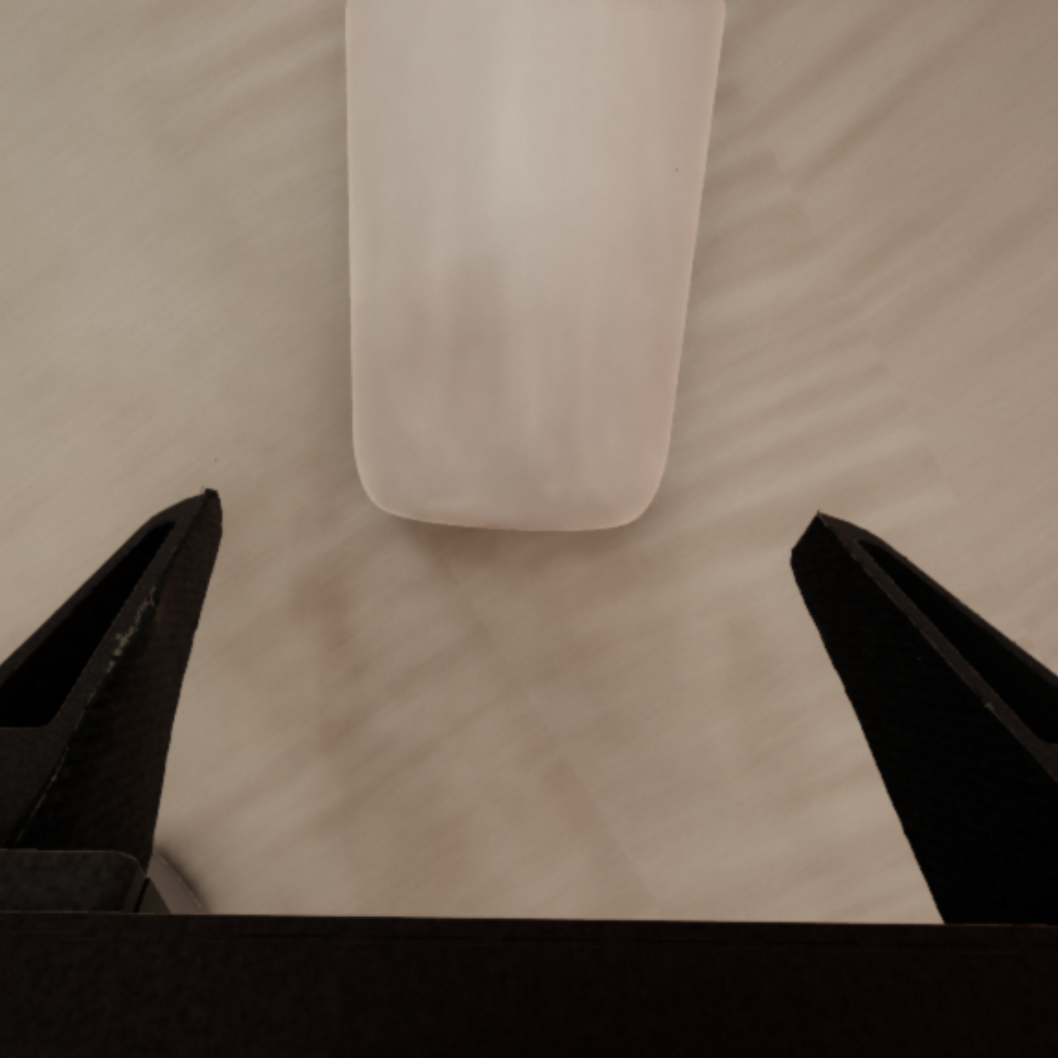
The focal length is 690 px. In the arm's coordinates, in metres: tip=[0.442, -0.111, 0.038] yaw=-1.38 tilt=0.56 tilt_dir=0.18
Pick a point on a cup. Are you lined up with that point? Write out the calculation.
Cup: pixel (469, 252)
Spot straight below the gripper: (492, 514)
Offset right in the picture ≈ -0.010 m
Offset up in the picture ≈ 0.050 m
Picture right, in the arm's axes = (cos(yaw), sin(yaw)) = (cos(-1.38), sin(-1.38)) = (0.190, -0.982)
Picture up, in the arm's axes = (-sin(yaw), cos(yaw)) = (0.982, 0.190)
Move = offset right × picture right + offset up × picture up = -0.010 × (0.190, -0.982) + 0.050 × (0.982, 0.190) = (0.047, 0.019) m
New position = tip + move = (0.442, -0.111) + (0.047, 0.019) = (0.489, -0.092) m
Distance to move = √(0.047² + 0.019²) = 0.051 m
Lined up (within 0.02 m)? 0.051 ≥ 0.02, so no
